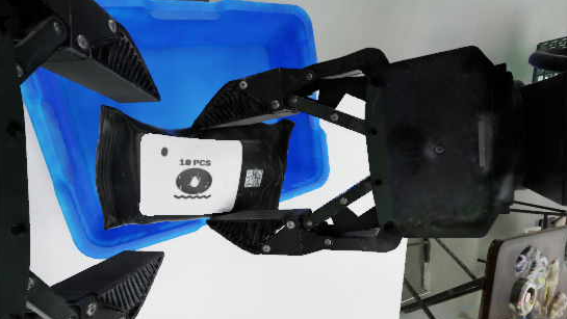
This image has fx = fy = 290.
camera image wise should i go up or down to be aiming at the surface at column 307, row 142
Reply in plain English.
Up, in its own frame.
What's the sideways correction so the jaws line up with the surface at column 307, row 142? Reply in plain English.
About 4 inches to the right.
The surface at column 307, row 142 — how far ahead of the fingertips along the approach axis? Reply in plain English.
The surface at column 307, row 142: 9 inches.
